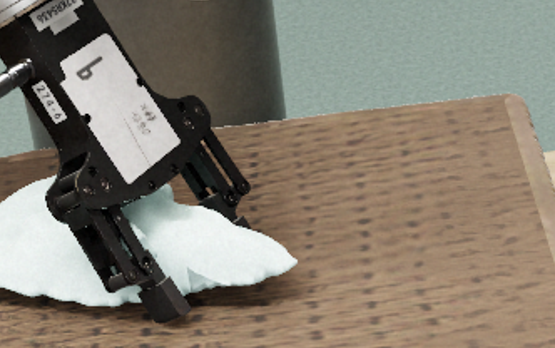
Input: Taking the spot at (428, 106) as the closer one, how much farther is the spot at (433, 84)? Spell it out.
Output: sixty-two inches
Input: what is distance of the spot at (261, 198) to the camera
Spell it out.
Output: forty inches
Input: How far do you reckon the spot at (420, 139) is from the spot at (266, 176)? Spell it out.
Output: three inches
